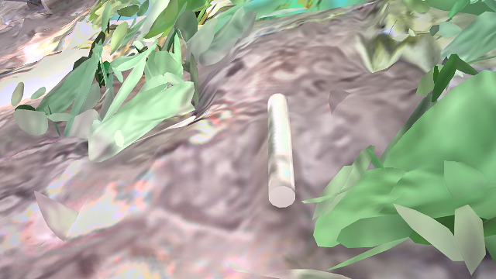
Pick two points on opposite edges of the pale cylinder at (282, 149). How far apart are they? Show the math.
True size: about 1.3 cm
Endpoints: (268, 150), (292, 149)
Apparent size = sqrt((292 - 268)^2 + (150 - 149)^2) = 24 px
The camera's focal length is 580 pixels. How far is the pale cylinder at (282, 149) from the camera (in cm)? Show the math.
Depth = focal length * true size / apparent size = 580 * 1.3 / 24 = 31.4 cm
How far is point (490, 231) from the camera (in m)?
0.237
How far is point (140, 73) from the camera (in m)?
0.468
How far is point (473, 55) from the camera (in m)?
0.322
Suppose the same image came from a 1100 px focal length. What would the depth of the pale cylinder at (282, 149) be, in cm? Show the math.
Depth = focal length * true size / apparent size = 1100 * 1.3 / 24 = 59.6 cm
